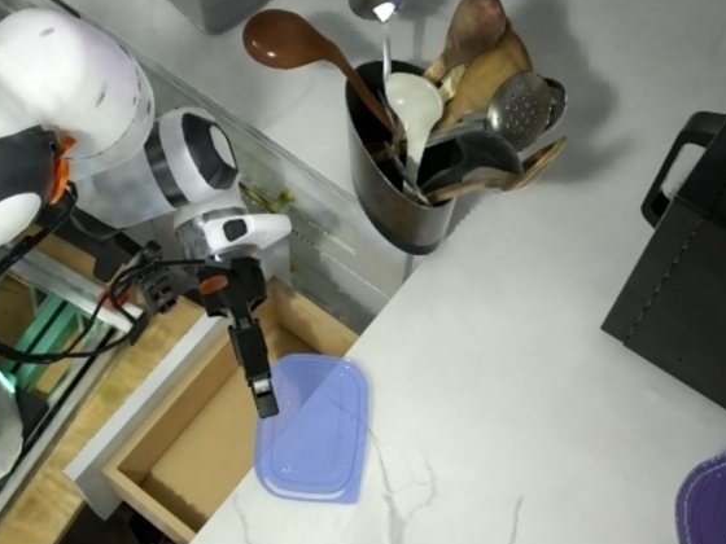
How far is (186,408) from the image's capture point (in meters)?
1.364

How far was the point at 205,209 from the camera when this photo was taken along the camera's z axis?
1.206 meters

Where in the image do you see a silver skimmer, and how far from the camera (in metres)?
(537,110), 1.098 metres

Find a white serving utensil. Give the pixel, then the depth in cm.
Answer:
(410, 104), 122.5 cm

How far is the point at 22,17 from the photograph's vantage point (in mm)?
821

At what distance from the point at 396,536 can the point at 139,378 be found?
0.452 m

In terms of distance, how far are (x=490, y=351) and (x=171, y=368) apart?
0.370 metres

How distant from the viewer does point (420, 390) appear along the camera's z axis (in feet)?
4.053

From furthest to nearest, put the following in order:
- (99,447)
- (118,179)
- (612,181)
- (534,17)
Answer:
(534,17) → (612,181) → (99,447) → (118,179)

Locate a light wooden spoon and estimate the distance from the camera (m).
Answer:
(534, 165), 1.010 m

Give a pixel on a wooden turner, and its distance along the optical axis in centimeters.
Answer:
[471, 30], 115.5 centimeters

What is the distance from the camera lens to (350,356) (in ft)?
4.101

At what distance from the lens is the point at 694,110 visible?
1409mm

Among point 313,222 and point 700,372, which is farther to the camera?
point 313,222

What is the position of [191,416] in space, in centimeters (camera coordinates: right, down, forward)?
(-21.9, 18.4, 140.0)

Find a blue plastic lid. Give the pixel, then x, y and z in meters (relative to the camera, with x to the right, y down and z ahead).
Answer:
(341,446), at (-0.023, 0.188, 1.192)

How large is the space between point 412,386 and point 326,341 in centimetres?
20.8

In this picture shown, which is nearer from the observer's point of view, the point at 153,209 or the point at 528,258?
the point at 153,209

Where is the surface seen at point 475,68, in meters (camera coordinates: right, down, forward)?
(0.118, -0.215, 1.169)

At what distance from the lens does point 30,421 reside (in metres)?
1.343

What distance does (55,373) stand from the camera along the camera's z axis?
1.436m

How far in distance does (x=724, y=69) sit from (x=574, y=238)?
327mm

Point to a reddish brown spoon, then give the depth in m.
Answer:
(263,38), 1.169 m
